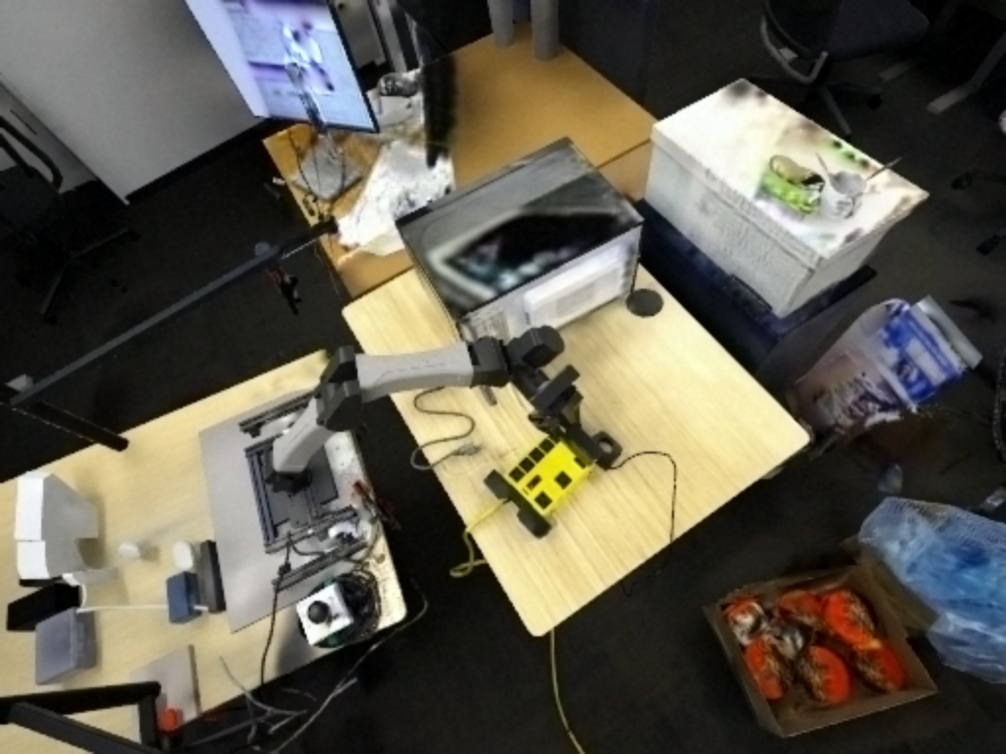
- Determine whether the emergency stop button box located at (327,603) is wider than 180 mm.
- no
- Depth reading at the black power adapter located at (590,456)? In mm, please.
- 914 mm
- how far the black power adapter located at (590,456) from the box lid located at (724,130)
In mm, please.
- 877 mm
